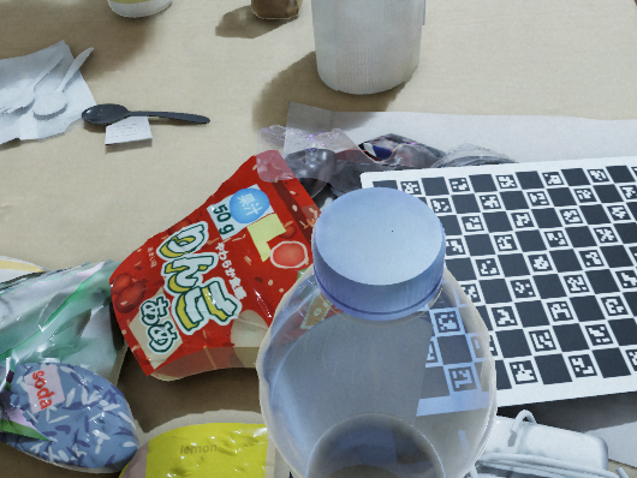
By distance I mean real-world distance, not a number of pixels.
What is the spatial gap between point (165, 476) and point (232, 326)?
0.10 metres

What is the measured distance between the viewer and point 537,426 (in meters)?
0.31

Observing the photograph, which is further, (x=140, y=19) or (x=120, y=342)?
(x=140, y=19)

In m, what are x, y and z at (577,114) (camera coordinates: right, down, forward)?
(0.261, -0.125, 0.532)

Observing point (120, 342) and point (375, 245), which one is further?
point (120, 342)

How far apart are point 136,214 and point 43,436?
21.6 centimetres

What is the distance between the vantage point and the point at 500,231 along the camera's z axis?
404 mm

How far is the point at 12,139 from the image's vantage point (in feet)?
1.90

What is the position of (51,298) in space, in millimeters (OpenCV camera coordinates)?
(-191, 43, 399)

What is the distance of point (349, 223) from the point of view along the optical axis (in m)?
0.12

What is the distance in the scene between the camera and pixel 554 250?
0.39 m

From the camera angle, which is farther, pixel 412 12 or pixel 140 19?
pixel 140 19

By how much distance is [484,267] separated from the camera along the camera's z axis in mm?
385

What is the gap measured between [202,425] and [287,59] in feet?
1.42

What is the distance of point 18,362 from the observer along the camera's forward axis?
0.36 meters

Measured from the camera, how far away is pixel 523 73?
0.58 metres

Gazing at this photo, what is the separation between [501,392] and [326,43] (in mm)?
382
